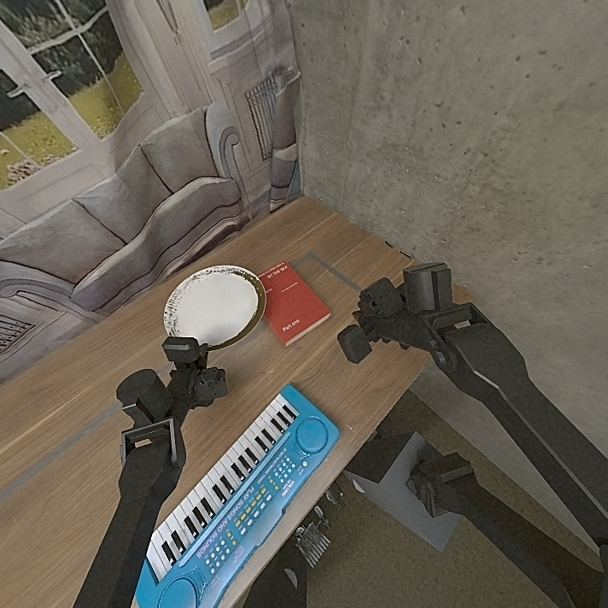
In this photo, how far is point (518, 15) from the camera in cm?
38.6

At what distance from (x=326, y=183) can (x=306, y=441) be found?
33.07 inches

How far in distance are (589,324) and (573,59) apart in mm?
529

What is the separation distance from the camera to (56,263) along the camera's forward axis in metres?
0.56

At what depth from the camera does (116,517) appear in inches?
11.61

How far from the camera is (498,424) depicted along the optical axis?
1069 mm

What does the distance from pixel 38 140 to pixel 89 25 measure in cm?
20.6

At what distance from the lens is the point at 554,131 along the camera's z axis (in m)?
0.44

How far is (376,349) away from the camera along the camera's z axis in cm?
68.1

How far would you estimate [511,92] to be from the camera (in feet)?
1.46

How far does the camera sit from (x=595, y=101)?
1.278ft

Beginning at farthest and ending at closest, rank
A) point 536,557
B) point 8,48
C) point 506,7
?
point 506,7 → point 8,48 → point 536,557

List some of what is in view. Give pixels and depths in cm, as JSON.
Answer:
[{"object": "blue keyboard", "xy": [213, 530], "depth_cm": 46.4}, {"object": "white plate", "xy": [220, 321], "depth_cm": 62.1}, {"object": "red book", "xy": [294, 315], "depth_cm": 69.7}]

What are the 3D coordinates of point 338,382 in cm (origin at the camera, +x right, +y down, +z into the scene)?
(8.6, 19.7, 63.8)

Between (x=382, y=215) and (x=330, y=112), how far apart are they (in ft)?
1.14

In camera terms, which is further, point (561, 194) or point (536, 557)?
point (561, 194)

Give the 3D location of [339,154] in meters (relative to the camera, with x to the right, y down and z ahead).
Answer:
(0.114, -0.489, 0.796)

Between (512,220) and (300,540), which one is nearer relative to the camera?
(512,220)
